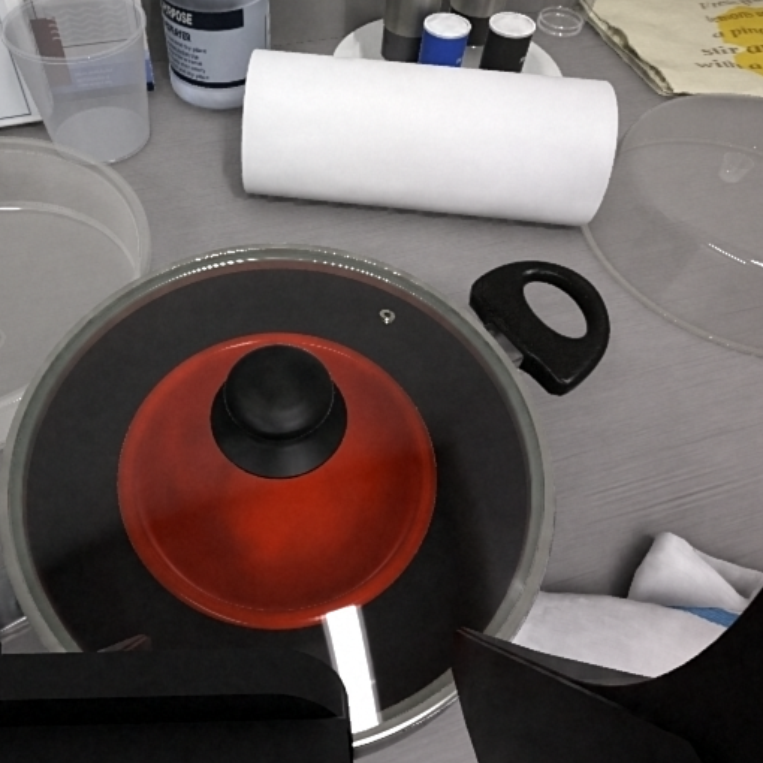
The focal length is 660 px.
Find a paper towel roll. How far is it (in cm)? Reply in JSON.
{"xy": [313, 127], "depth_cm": 50.1}
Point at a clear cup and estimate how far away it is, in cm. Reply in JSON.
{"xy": [65, 50], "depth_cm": 59.4}
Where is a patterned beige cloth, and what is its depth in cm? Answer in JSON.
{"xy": [673, 54], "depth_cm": 70.6}
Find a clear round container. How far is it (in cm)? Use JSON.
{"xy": [721, 211], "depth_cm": 47.4}
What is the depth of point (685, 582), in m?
0.342
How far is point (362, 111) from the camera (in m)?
0.498
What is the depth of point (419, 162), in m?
0.503
